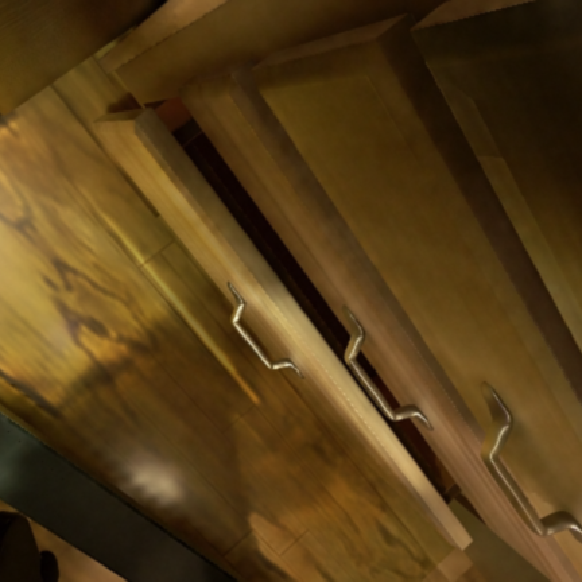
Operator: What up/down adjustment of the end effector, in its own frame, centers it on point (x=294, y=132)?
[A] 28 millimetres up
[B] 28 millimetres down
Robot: B
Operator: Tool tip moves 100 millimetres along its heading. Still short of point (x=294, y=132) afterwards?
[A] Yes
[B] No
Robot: A
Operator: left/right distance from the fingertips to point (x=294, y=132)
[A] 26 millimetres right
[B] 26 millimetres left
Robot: B
